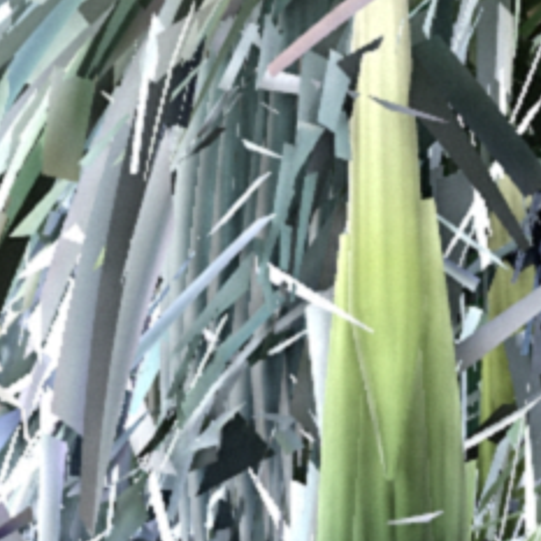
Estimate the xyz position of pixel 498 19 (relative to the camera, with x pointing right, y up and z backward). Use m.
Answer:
(0.073, 0.090, -0.166)

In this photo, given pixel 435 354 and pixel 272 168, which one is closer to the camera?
pixel 435 354

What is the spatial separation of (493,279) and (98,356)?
129mm

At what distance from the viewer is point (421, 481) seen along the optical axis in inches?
5.16

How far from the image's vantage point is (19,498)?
0.262m

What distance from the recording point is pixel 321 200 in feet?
0.584

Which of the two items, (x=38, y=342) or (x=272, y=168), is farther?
(x=272, y=168)

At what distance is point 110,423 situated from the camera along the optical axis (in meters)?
0.130

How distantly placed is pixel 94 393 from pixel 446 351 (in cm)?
9.1

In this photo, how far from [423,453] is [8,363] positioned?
51.1cm

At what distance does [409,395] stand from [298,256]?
0.056 m

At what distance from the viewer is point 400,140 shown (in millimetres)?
158

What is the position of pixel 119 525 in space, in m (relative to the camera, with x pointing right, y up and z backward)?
(-0.059, -0.090, -0.181)

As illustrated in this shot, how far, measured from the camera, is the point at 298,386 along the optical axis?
17.5 cm

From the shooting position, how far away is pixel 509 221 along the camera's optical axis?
125 millimetres

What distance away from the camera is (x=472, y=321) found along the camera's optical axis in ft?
0.498

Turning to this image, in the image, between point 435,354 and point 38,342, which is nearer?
point 435,354

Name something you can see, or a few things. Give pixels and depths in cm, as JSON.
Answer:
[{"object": "leek", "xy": [402, 379], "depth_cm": 13.7}]
